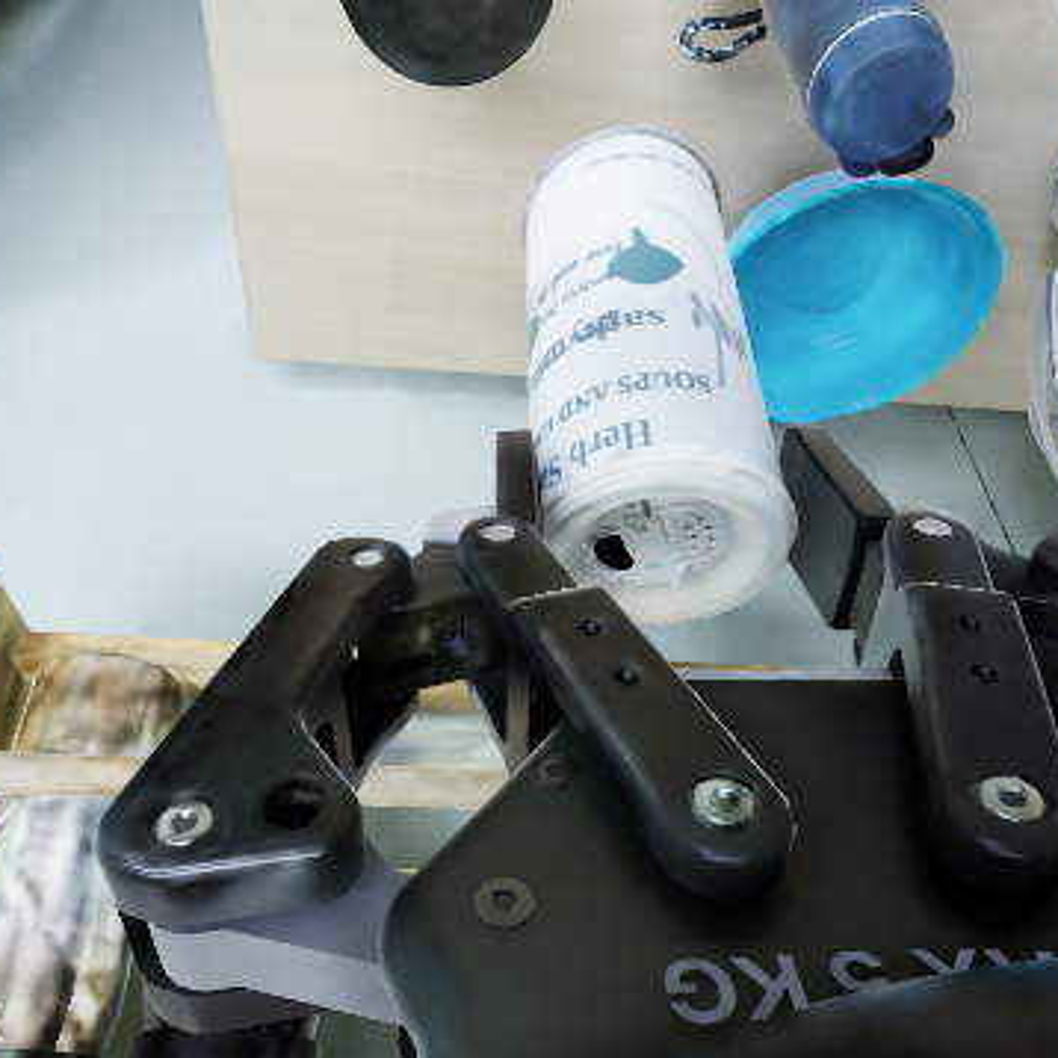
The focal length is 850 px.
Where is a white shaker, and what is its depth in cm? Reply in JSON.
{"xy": [645, 317], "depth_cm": 16.2}
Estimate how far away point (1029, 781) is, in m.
0.077
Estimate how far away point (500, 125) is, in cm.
32.0
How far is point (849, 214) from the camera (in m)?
0.344
